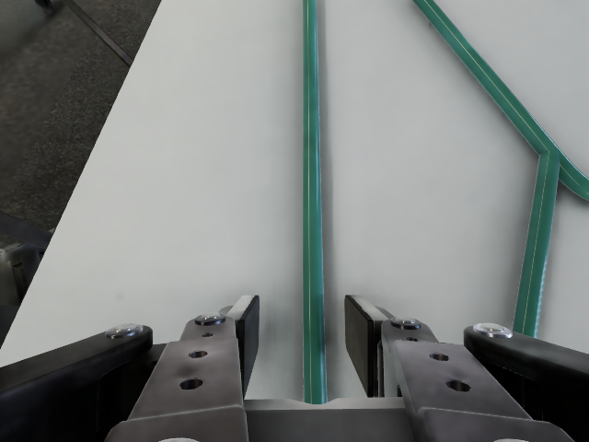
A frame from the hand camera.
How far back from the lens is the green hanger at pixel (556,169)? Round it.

approx. 0.14 meters

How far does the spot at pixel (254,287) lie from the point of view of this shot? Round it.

approx. 0.13 meters

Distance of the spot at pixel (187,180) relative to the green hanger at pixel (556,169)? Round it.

approx. 0.18 meters

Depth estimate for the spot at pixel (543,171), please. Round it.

approx. 0.14 meters

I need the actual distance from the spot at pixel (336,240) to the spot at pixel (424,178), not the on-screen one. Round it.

approx. 0.06 meters

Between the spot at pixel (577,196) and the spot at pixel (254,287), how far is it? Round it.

approx. 0.16 meters

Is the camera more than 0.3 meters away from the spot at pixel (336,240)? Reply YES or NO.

NO

